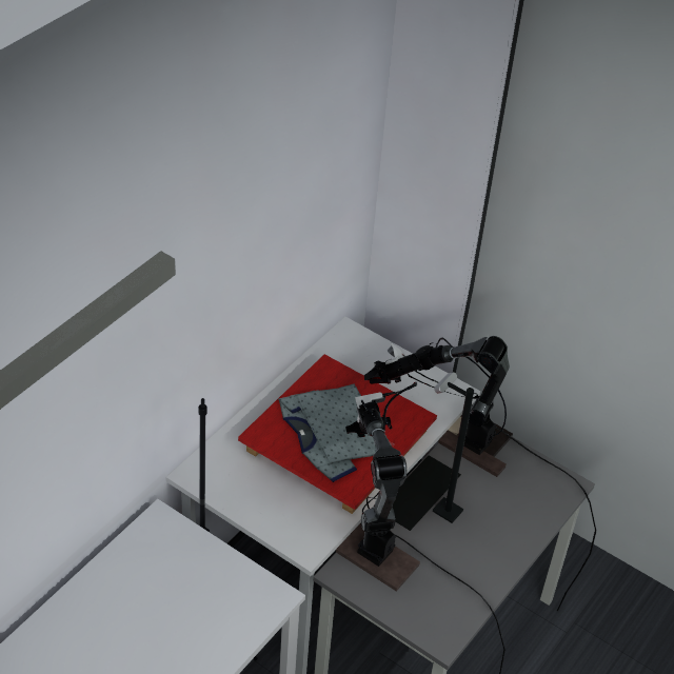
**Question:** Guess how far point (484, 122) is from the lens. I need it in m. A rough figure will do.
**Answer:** 4.2 m

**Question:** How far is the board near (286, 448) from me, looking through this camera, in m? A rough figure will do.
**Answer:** 4.4 m

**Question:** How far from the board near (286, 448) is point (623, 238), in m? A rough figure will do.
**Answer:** 1.3 m

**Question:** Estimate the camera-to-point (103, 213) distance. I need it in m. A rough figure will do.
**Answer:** 3.4 m

